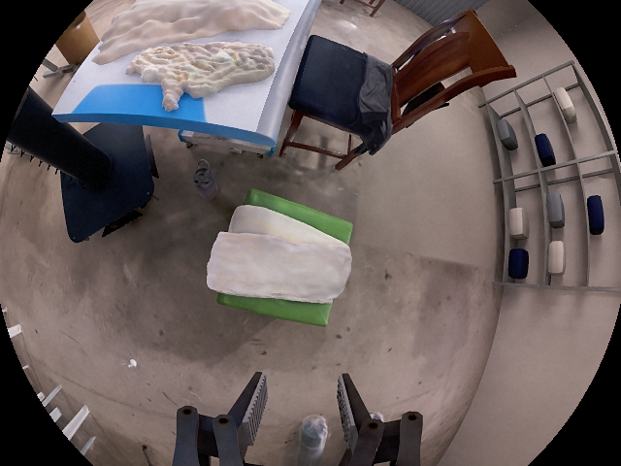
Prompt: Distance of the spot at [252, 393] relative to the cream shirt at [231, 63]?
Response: I'd say 46 cm.

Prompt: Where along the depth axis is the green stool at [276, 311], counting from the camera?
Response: I'd say 67 cm.

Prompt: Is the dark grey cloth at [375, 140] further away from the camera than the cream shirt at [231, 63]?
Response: yes

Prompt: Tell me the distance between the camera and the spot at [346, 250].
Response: About 75 cm from the camera.

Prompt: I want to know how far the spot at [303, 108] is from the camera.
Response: Its depth is about 68 cm.

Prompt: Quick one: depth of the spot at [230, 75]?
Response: 29 cm from the camera.

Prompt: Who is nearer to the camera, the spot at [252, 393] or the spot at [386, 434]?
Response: The spot at [386, 434], by the look of it.

